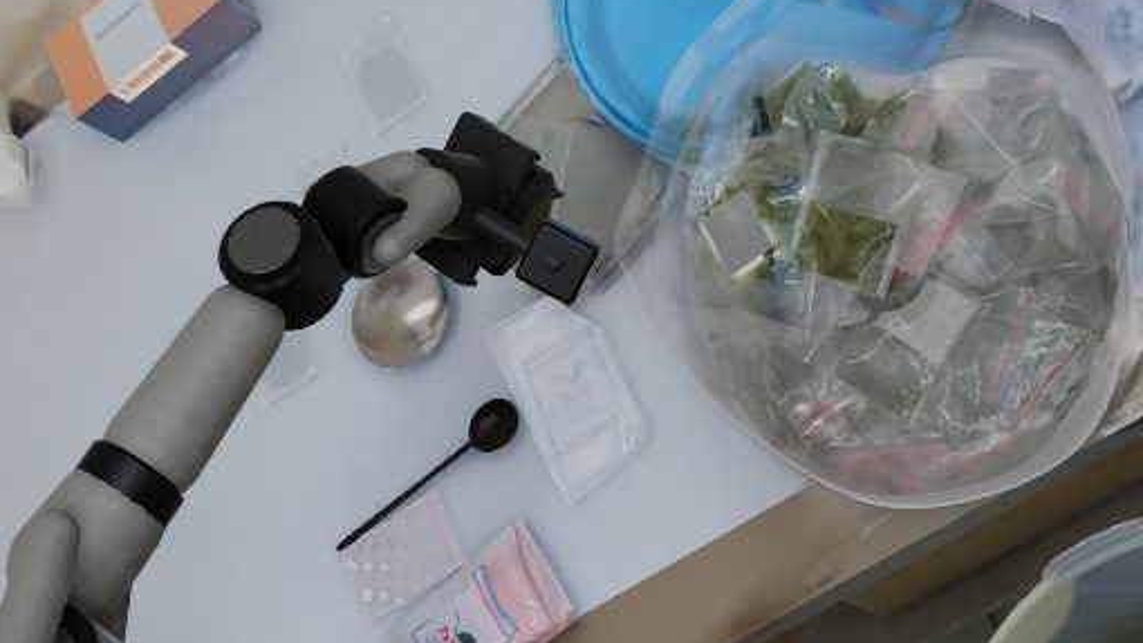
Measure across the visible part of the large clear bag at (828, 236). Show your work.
Actual size ≈ 30.5 cm
Edge pixels: (614, 236), (1127, 236)
Size in pixels = 1127 - 614 = 513 px
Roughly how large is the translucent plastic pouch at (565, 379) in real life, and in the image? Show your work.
Actual size ≈ 14.5 cm
Edge pixels: (528, 305), (612, 472)
Size in pixels = sqrt((612 - 528)^2 + (472 - 305)^2) = 187 px
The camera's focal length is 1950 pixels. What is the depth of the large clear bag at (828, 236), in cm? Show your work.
Distance from the camera = focal length * actual size / size in pixels = 1950 * 30.5 / 513 = 115.9 cm
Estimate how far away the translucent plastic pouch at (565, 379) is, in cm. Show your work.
Distance from the camera = focal length * actual size / size in pixels = 1950 * 14.5 / 187 = 151.2 cm
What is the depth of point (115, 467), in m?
1.117
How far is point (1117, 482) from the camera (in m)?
1.859
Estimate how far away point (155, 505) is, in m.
1.120
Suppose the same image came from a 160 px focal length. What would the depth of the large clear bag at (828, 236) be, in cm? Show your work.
Distance from the camera = focal length * actual size / size in pixels = 160 * 30.5 / 513 = 9.5 cm
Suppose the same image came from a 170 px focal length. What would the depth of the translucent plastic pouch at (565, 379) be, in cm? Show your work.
Distance from the camera = focal length * actual size / size in pixels = 170 * 14.5 / 187 = 13.2 cm
